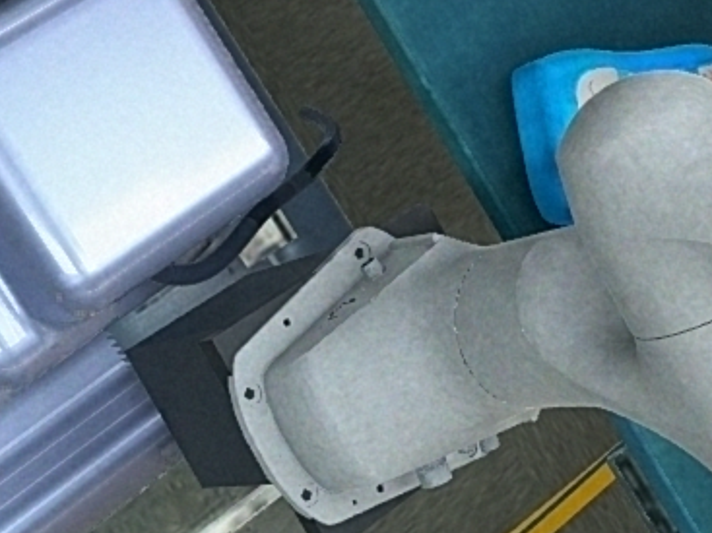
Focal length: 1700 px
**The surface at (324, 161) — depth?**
Somewhere near 4.7 feet.

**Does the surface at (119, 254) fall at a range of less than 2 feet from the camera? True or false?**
false

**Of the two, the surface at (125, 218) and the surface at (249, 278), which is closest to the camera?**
the surface at (125, 218)

